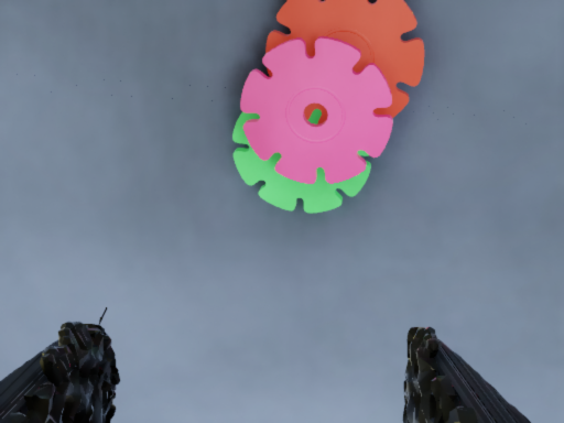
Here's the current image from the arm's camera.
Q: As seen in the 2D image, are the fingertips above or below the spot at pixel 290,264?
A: below
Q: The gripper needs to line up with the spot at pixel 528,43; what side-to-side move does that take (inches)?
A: 2.1 inches to the right
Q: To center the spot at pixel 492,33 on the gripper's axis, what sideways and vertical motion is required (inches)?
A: 1.8 inches to the right; 1.2 inches up
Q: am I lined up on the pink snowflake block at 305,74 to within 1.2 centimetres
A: no
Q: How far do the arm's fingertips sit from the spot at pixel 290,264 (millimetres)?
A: around 80 millimetres
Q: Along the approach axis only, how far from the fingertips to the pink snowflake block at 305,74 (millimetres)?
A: around 62 millimetres
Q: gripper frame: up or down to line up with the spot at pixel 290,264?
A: down
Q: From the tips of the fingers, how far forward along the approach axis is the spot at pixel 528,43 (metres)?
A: around 0.061 metres
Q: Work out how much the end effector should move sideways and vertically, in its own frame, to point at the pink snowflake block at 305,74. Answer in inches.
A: 0.3 inches to the right; 0.9 inches up
